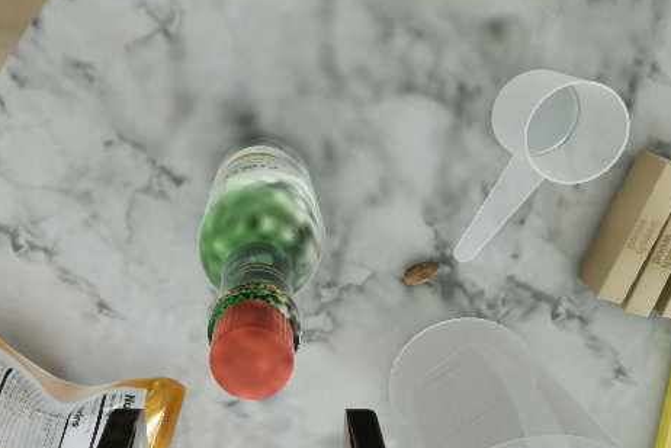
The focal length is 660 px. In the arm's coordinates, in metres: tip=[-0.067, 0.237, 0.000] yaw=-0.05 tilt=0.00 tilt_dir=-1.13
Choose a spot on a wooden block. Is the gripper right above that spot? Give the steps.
Wooden block: pixel (625, 255)
Where the gripper would land: (249, 366)
Offset right in the picture: about 0.184 m
Offset up in the picture: about -0.031 m, after correcting for the viewing angle (in raw pixels, the point is above the landing spot)
Picture right, in the arm's axes = (cos(yaw), sin(yaw)) = (cos(-0.05), sin(-0.05)) = (0.999, -0.050)
Picture up, in the arm's axes = (-sin(yaw), cos(yaw)) = (0.050, 0.999)
Move = offset right * picture right + offset up * picture up = 0.184 * (0.999, -0.050) + (-0.031) * (0.050, 0.999) = (0.182, -0.040) m
Goal = tip + move = (-0.067, 0.237) + (0.182, -0.040) = (0.115, 0.197) m
Length of the move = sqrt(0.182^2 + (-0.040)^2) = 0.186 m
Lined up (within 0.02 m)? 0.186 >= 0.02, so no
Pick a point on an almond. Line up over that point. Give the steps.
Almond: pixel (421, 268)
Where the gripper would land: (249, 366)
Offset right in the picture: about 0.086 m
Offset up in the picture: about -0.046 m, after correcting for the viewing angle (in raw pixels, the point is above the landing spot)
Picture right, in the arm's axes = (cos(yaw), sin(yaw)) = (cos(-0.05), sin(-0.05)) = (0.999, -0.050)
Picture up, in the arm's axes = (-sin(yaw), cos(yaw)) = (0.050, 0.999)
Move = offset right * picture right + offset up * picture up = 0.086 * (0.999, -0.050) + (-0.046) * (0.050, 0.999) = (0.084, -0.050) m
Goal = tip + move = (-0.067, 0.237) + (0.084, -0.050) = (0.017, 0.187) m
Length of the move = sqrt(0.084^2 + (-0.050)^2) = 0.098 m
Lined up already (within 0.02 m)? 0.098 >= 0.02, so no
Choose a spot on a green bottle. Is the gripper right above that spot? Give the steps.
Green bottle: pixel (244, 211)
Where the gripper would land: (249, 366)
Offset right in the picture: about -0.004 m
Offset up in the picture: about 0.020 m
Picture right, in the arm's axes = (cos(yaw), sin(yaw)) = (cos(-0.05), sin(-0.05)) = (0.999, -0.050)
Picture up, in the arm's axes = (-sin(yaw), cos(yaw)) = (0.050, 0.999)
Move = offset right * picture right + offset up * picture up = -0.004 * (0.999, -0.050) + 0.020 * (0.050, 0.999) = (-0.003, 0.020) m
Goal = tip + move = (-0.067, 0.237) + (-0.003, 0.020) = (-0.070, 0.257) m
Length of the move = sqrt((-0.003)^2 + 0.020^2) = 0.02022 m
Lined up (within 0.02 m)? 0.02022 >= 0.02, so no
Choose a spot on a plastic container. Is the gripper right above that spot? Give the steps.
Plastic container: pixel (449, 406)
Where the gripper would land: (249, 366)
Offset right in the picture: about 0.085 m
Offset up in the picture: about -0.082 m
Picture right, in the arm's axes = (cos(yaw), sin(yaw)) = (cos(-0.05), sin(-0.05)) = (0.999, -0.050)
Picture up, in the arm's axes = (-sin(yaw), cos(yaw)) = (0.050, 0.999)
Move = offset right * picture right + offset up * picture up = 0.085 * (0.999, -0.050) + (-0.082) * (0.050, 0.999) = (0.081, -0.086) m
Goal = tip + move = (-0.067, 0.237) + (0.081, -0.086) = (0.014, 0.151) m
Length of the move = sqrt(0.081^2 + (-0.086)^2) = 0.118 m
Lined up (within 0.02 m)? 0.118 >= 0.02, so no
